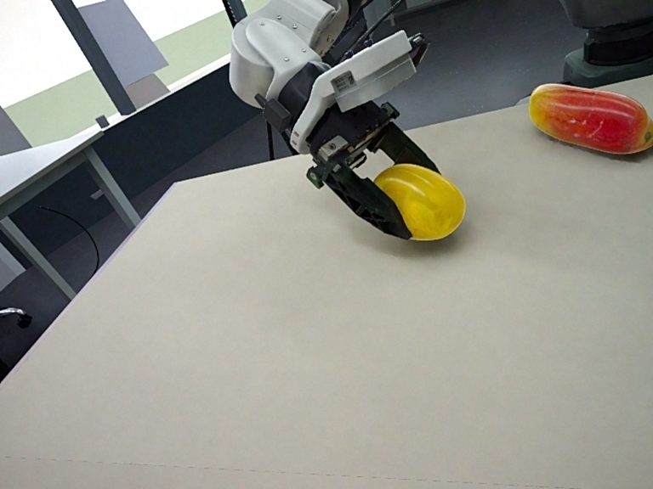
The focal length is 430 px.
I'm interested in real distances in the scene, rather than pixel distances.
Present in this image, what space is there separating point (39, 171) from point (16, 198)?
3.57 inches

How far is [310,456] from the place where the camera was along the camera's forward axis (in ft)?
0.723

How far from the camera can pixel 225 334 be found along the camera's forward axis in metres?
0.318

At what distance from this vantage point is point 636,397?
0.193 metres

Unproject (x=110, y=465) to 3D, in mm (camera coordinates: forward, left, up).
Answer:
(256, 129, -133)

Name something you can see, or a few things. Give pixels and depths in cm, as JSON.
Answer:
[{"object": "yellow fruit", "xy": [434, 209], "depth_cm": 29.0}]

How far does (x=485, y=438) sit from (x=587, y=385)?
5.6 cm

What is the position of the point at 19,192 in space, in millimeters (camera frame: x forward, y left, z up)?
(1152, 827, 141)

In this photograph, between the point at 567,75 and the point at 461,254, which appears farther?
the point at 567,75

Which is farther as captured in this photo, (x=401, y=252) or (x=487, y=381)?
(x=401, y=252)

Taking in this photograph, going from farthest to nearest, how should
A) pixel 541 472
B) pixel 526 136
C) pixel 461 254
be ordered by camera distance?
pixel 526 136, pixel 461 254, pixel 541 472

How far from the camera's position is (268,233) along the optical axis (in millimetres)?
417

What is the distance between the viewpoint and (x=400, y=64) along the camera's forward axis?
0.262 metres

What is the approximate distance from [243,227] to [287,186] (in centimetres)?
7.9

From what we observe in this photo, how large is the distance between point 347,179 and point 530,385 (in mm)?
171

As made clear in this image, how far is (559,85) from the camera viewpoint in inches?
14.81

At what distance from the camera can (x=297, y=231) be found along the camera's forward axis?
402mm

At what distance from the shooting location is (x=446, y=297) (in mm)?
277
